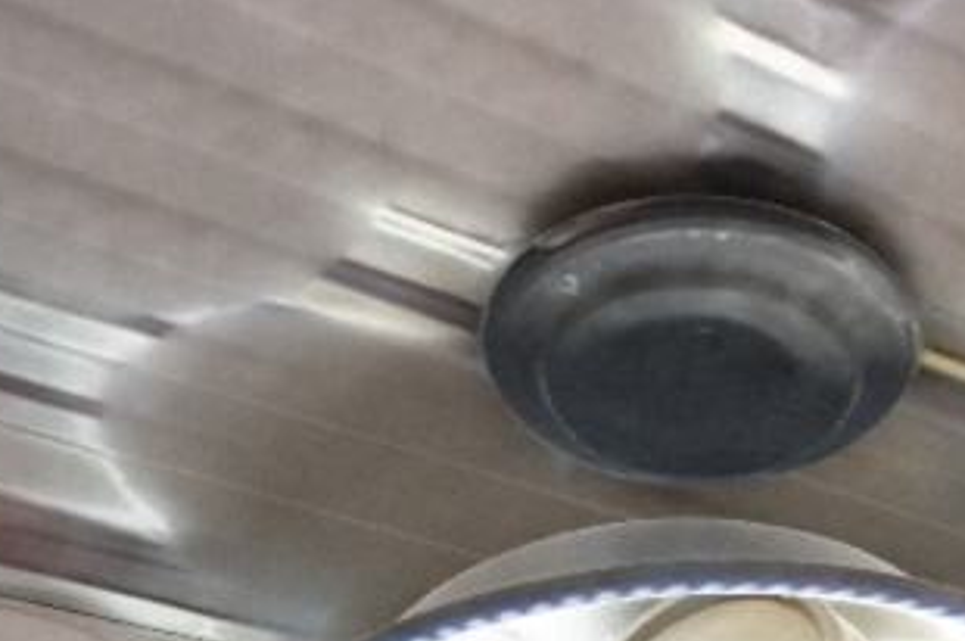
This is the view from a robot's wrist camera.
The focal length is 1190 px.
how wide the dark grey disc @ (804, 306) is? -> about 87 mm
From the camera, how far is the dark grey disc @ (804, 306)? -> about 220 mm
